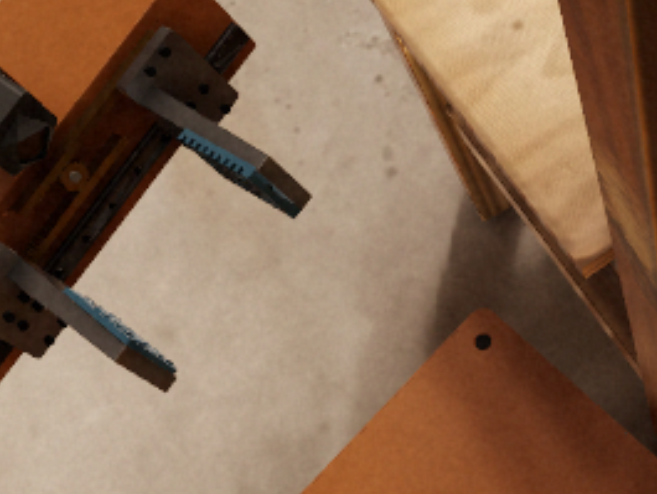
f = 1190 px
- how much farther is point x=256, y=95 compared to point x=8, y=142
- 0.868 metres
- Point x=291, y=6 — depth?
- 1.276 metres
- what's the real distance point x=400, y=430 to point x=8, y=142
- 0.494 metres
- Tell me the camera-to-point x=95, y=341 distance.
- 0.359 metres
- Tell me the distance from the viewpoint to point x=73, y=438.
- 1.181 metres
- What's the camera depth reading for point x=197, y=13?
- 0.426 metres
